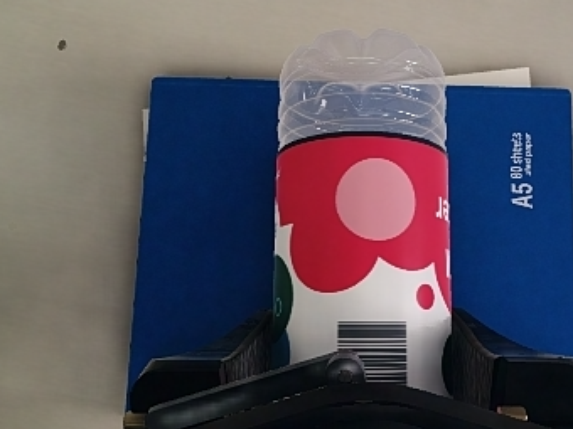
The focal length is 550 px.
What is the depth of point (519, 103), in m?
0.247
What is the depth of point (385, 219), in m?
0.170
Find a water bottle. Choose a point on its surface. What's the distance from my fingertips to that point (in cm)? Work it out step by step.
Where the fingertips would meet: at (361, 336), depth ≈ 20.4 cm
Water bottle: at (376, 101), depth ≈ 17.5 cm
Ahead = object depth - fingertip depth = 17.5 - 20.4 = -2.9 cm
Right of the fingertips ≈ 0.5 cm
Down from the fingertips ≈ -7.9 cm
Distance = sqrt(ahead^2 + right^2 + down^2) = sqrt((-2.9)^2 + 0.5^2 + (-7.9)^2) = 8.4 cm
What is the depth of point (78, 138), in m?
0.257
